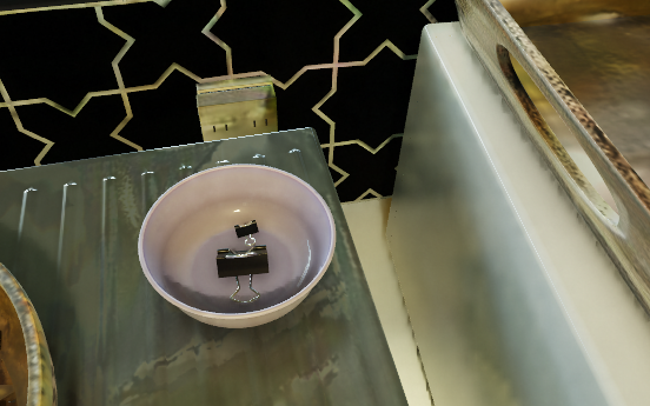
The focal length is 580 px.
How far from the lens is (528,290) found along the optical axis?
347mm

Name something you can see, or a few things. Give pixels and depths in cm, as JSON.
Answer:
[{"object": "lilac bowl", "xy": [190, 252], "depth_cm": 37.8}, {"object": "black binder clip", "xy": [238, 261], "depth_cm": 36.1}]

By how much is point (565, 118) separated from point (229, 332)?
8.85 inches

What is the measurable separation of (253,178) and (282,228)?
3.9 centimetres

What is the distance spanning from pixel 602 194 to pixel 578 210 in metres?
0.02

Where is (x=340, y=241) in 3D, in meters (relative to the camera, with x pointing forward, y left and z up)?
(0.396, -0.010, -0.027)

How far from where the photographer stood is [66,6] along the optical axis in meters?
0.49

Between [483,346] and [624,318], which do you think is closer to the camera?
[624,318]

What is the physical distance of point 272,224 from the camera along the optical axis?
39.5 centimetres

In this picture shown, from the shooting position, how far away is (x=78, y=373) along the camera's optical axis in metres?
0.32

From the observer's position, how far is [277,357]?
337 mm

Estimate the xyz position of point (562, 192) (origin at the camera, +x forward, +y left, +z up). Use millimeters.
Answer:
(363, -145, 6)

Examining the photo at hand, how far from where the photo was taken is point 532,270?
33.9 centimetres

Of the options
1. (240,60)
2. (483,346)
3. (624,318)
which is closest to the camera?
(624,318)

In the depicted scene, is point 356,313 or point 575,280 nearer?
point 575,280

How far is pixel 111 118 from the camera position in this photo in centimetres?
58.1

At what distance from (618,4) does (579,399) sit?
33.5 cm

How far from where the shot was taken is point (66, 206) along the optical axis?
0.41 meters
